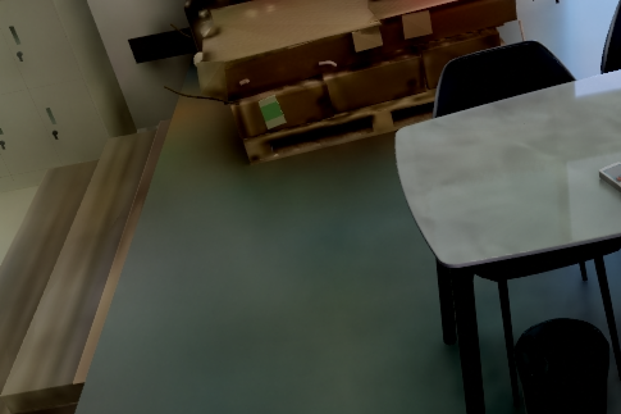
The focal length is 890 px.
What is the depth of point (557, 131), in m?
2.19
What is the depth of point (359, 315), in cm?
290.5
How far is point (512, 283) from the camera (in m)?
2.91
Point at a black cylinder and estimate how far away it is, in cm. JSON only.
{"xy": [565, 363], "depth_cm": 241.7}
